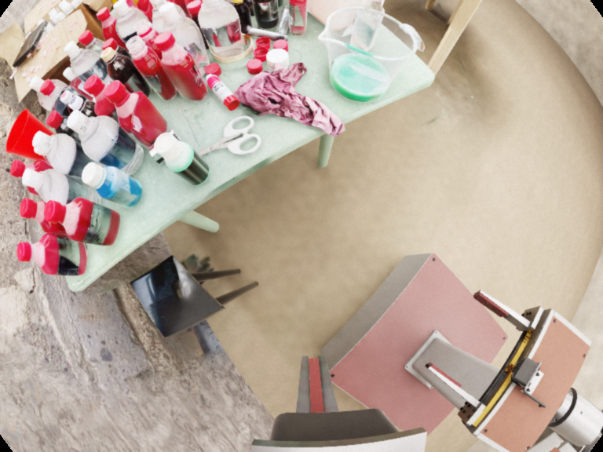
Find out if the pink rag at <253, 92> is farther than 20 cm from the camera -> yes
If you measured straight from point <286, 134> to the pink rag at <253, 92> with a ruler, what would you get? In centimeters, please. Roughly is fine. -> Just about 9 cm.
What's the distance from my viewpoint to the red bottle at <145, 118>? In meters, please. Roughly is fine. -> Depth: 0.33 m.
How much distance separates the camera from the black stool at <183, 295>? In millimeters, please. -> Approximately 477 mm.
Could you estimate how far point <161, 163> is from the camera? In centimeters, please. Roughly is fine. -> That's 40 cm.
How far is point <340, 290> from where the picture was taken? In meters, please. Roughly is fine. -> Around 1.09 m.
